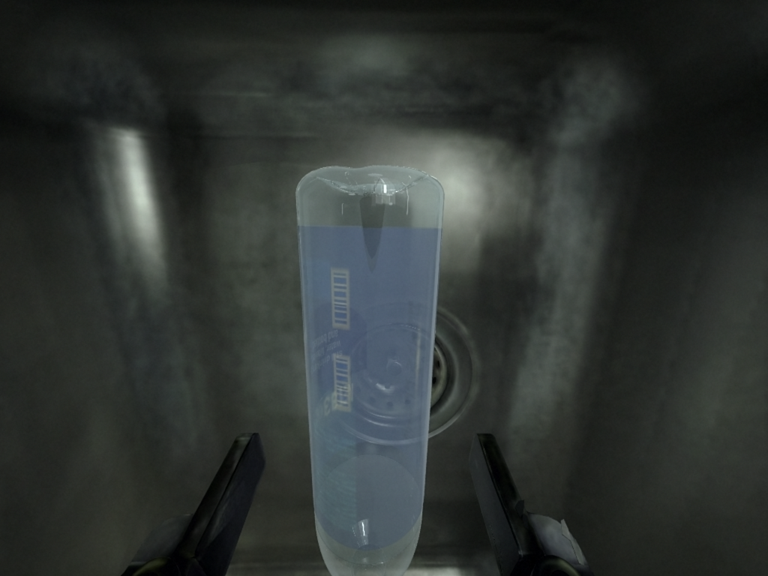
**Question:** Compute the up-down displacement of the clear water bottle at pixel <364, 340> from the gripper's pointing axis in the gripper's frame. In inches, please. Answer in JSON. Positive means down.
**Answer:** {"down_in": -1.4}

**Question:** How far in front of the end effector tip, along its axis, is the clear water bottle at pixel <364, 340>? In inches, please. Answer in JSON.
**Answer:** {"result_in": 0.3}

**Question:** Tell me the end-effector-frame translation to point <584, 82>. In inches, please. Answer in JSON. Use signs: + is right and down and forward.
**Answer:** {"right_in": 4.4, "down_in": -5.6, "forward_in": 3.4}

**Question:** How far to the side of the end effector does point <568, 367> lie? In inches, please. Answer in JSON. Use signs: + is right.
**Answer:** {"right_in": 5.0}

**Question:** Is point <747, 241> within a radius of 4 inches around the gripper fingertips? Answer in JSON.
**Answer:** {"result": false}

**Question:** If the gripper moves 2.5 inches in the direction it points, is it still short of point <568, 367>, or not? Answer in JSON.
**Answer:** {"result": false}

